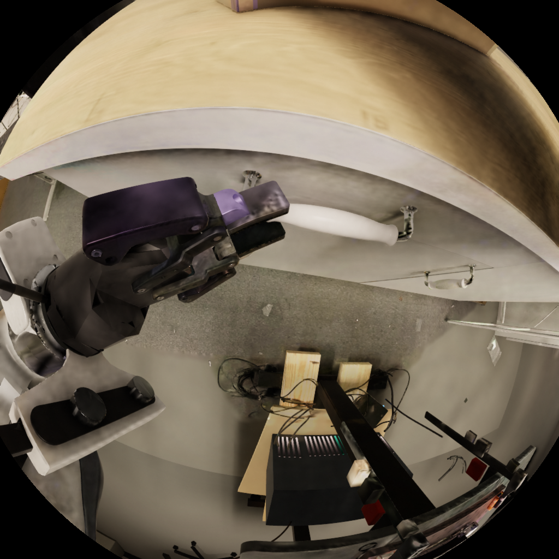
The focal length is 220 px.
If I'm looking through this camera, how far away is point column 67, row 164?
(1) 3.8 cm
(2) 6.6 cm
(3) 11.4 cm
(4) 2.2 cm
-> 3
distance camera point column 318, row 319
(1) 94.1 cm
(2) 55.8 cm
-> 1
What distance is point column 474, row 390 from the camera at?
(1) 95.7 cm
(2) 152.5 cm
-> 1
